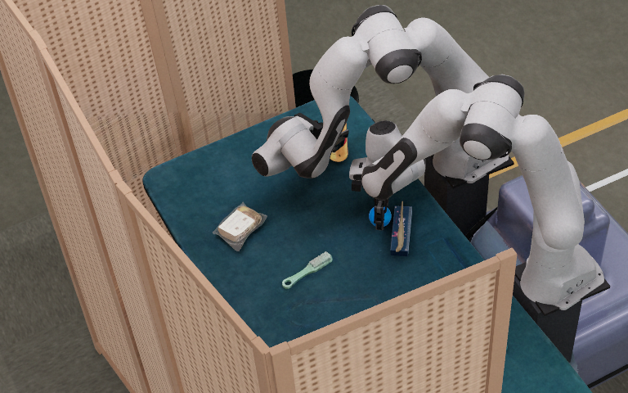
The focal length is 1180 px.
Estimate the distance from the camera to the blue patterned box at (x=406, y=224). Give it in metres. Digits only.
3.31

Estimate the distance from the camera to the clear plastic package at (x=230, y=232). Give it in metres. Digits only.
3.32

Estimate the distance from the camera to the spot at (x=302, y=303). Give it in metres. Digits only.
3.19

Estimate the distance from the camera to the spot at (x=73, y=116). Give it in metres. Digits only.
2.48

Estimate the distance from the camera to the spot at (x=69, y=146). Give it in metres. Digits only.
2.70

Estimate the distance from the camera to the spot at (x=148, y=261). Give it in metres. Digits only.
2.34

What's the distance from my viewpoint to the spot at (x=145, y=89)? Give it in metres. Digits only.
3.45

